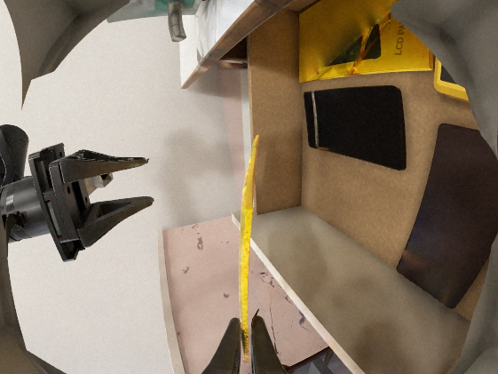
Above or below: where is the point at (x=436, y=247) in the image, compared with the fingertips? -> above
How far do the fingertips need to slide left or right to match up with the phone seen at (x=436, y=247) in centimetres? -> right 15.9 centimetres
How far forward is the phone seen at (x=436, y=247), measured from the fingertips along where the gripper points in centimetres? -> 5.7 centimetres
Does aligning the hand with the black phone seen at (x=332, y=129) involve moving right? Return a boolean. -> true
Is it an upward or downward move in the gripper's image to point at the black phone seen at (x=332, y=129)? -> up
